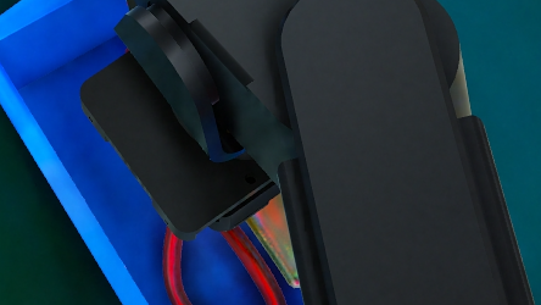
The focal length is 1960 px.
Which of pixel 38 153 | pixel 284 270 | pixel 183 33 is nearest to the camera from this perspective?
pixel 183 33

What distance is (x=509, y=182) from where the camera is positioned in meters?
0.873

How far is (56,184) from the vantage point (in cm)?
79.9

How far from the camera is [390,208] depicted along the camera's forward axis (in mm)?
500

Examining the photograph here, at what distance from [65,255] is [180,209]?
20.5 centimetres

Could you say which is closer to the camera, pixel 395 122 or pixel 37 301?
pixel 395 122

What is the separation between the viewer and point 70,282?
0.851 metres

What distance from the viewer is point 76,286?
850mm

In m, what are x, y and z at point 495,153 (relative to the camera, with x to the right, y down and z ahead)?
(0.101, 0.000, 0.877)

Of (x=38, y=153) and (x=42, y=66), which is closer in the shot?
(x=38, y=153)

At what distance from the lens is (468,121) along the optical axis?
52.1 centimetres

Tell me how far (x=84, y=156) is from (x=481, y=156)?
37.4 cm

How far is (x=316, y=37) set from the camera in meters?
0.534

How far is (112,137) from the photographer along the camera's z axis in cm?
66.5

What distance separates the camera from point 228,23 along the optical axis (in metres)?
0.557

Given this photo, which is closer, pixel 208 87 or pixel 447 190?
pixel 447 190

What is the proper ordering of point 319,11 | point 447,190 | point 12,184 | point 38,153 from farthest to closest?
1. point 12,184
2. point 38,153
3. point 319,11
4. point 447,190

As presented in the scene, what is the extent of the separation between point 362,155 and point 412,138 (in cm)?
1.4

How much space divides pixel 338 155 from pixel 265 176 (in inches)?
6.09

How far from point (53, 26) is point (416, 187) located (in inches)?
14.31

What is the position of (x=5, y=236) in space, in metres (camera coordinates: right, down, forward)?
(-0.116, 0.037, 0.856)

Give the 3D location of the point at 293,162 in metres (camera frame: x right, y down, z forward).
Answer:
(0.006, 0.003, 0.524)

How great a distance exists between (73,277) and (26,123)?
82 mm
